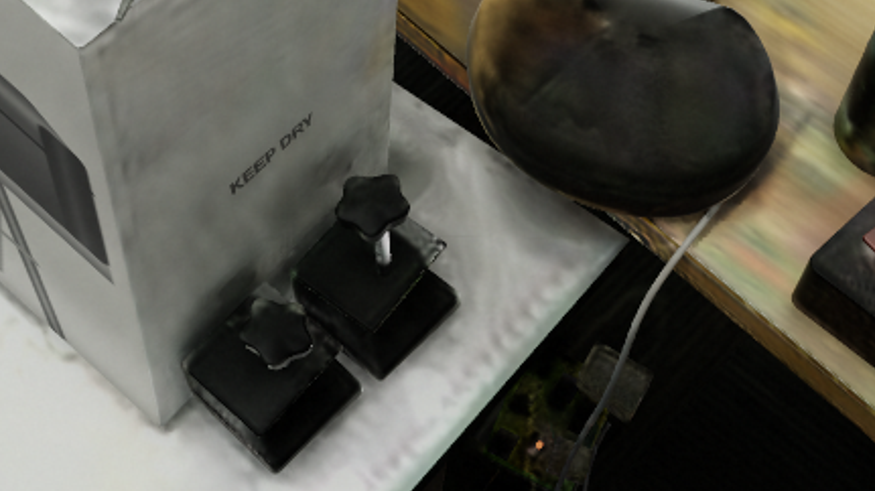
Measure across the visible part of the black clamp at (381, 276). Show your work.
Physical size: about 10.9 cm
Edge pixels: (331, 226), (435, 330)
Size in the image = sqrt((435 - 331)^2 + (330 - 226)^2) = 147 px
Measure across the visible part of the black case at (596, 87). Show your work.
Physical size: about 21.0 cm
Edge pixels: (467, 47), (773, 142)
Size in the image = sqrt((773 - 467)^2 + (142 - 47)^2) = 320 px
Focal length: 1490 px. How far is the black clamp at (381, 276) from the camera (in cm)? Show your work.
Depth = focal length * physical size / size in the image = 1490 * 10.9 / 147 = 110.5 cm
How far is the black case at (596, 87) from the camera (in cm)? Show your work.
Depth = focal length * physical size / size in the image = 1490 * 21.0 / 320 = 97.8 cm
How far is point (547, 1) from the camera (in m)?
1.02
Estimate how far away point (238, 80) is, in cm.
83.2
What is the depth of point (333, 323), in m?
1.06
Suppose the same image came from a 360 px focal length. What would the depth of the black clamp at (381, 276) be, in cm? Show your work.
Depth = focal length * physical size / size in the image = 360 * 10.9 / 147 = 26.7 cm
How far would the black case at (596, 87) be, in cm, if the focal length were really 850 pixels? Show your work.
Depth = focal length * physical size / size in the image = 850 * 21.0 / 320 = 55.8 cm
